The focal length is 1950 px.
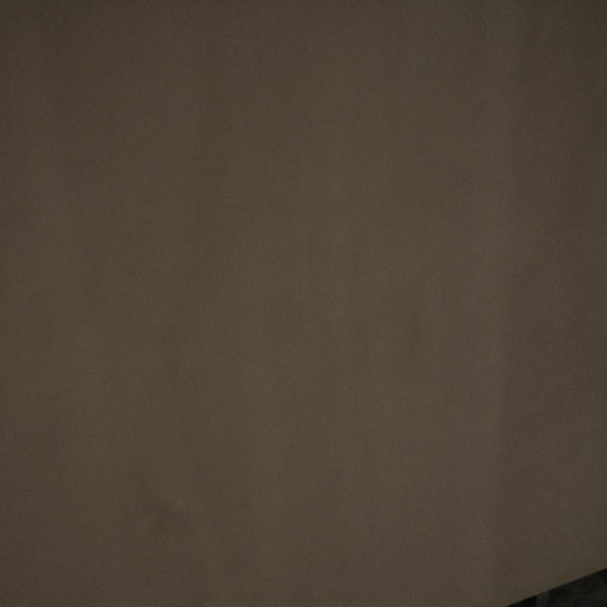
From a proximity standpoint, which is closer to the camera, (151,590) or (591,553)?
(151,590)

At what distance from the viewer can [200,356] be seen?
0.402 m

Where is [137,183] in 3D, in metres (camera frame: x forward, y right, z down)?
(0.365, -0.031, -0.022)

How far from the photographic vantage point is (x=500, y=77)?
38.5cm

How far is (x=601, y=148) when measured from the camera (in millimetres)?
411

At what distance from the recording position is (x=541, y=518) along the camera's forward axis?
49.1cm

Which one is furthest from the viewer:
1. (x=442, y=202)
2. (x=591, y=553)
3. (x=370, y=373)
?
(x=591, y=553)

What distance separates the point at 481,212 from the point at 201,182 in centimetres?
6.8

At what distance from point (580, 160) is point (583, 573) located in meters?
0.147

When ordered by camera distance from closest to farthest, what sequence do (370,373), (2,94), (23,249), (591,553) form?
(2,94) → (23,249) → (370,373) → (591,553)

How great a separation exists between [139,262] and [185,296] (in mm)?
15

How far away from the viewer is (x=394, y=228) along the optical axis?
40.1 cm

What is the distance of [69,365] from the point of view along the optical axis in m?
0.388

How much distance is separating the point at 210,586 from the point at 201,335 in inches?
3.20

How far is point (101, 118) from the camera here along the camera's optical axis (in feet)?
1.152

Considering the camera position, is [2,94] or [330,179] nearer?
[2,94]

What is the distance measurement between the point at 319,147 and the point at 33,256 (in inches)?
2.32

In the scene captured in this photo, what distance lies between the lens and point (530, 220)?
0.416 metres

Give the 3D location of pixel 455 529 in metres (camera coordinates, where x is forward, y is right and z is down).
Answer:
(0.479, 0.037, 0.056)

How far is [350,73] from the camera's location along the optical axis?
1.209 ft

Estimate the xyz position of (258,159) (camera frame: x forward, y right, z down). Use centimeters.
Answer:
(37.3, -0.9, -2.8)

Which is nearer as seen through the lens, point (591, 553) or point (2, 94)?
point (2, 94)

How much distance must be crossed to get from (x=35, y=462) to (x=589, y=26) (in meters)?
0.143
